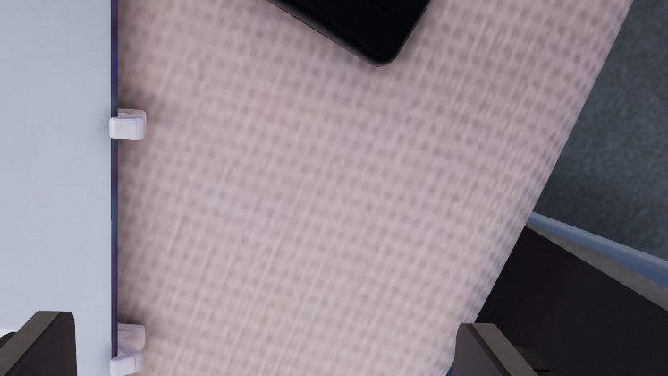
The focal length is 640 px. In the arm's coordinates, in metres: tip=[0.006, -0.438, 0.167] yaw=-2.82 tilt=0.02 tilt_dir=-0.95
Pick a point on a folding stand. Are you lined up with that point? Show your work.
Folding stand: pixel (131, 358)
Going straight down, the gripper lands at: (273, 178)
Offset right in the image ≈ -0.080 m
Offset up in the image ≈ -0.102 m
Image right, in the arm's axes = (cos(yaw), sin(yaw)) = (cos(-2.82), sin(-2.82)) = (-0.949, -0.316)
Image up, in the arm's axes = (-sin(yaw), cos(yaw)) = (0.316, -0.949)
Move = offset right · image right + offset up · image up = -0.080 · (-0.949, -0.316) + (-0.102) · (0.316, -0.949) = (0.044, 0.122) m
Goal = tip + move = (0.006, -0.438) + (0.044, 0.122) = (0.050, -0.316) m
Distance to move = √(0.044² + 0.122²) = 0.130 m
Lined up (within 0.02 m)? 0.130 ≥ 0.02, so no
